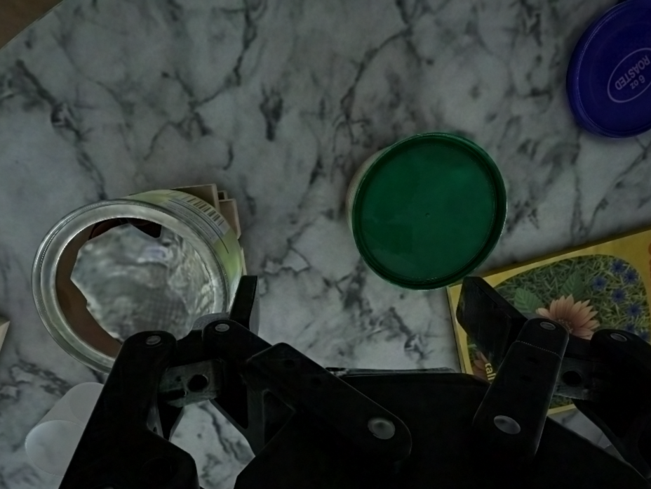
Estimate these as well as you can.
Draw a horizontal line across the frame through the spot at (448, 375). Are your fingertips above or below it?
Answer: above
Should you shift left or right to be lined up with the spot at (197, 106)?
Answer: left
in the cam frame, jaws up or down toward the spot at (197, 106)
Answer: up
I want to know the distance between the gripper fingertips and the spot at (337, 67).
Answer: ~15.7 centimetres
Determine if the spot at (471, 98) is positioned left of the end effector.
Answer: no
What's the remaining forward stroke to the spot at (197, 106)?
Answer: ~12.0 centimetres
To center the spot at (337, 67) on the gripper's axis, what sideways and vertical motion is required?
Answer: 0.3 centimetres to the right, 9.5 centimetres up
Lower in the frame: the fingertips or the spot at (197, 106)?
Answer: the fingertips
